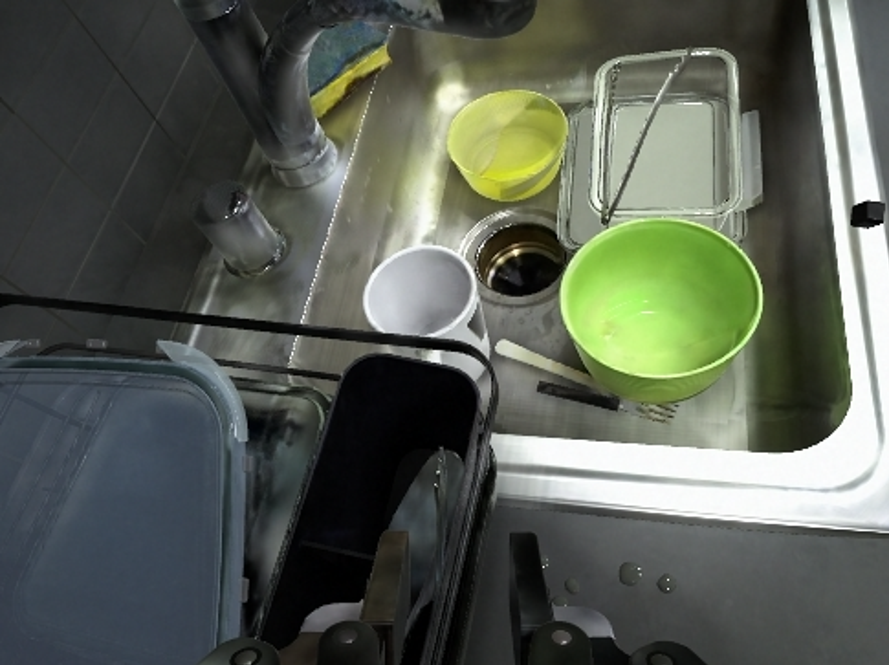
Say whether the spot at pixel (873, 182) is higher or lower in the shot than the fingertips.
The spot at pixel (873, 182) is higher in the shot.
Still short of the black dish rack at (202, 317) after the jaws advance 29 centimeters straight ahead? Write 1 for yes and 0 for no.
0
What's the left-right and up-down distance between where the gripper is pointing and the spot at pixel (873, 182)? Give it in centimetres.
About 27.2 centimeters right and 8.4 centimeters up.
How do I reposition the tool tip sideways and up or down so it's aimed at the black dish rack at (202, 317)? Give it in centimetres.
I'd say 13.1 centimeters left and 2.3 centimeters up.
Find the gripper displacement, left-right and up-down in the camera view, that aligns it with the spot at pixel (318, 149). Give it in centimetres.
Translate 11.9 centimeters left and 10.5 centimeters up.
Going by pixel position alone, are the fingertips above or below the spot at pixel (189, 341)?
The fingertips appear below the spot at pixel (189, 341) in the frame.
